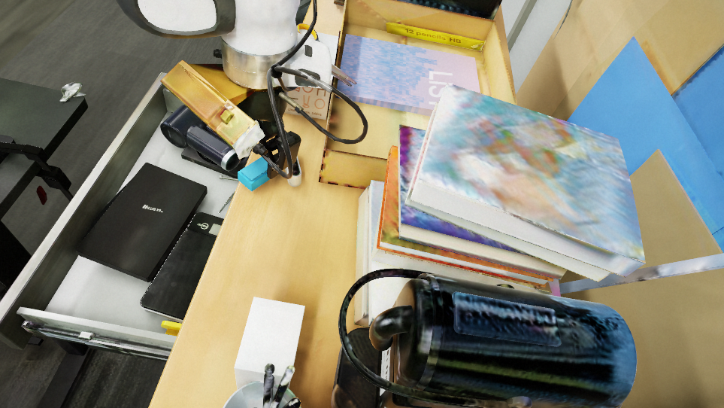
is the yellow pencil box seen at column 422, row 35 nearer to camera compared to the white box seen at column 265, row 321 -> no
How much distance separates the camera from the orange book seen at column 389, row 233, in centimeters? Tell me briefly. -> That's 49.0 cm.
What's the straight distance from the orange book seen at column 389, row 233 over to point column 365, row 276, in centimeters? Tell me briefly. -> Approximately 9.7 cm.
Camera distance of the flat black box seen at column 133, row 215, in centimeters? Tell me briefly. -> 72.9 cm, roughly.
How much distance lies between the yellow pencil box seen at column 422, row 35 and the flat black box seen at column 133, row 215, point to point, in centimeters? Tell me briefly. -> Somewhere around 73.7 cm.
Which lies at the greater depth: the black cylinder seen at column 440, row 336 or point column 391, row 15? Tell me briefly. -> I'd go with point column 391, row 15.
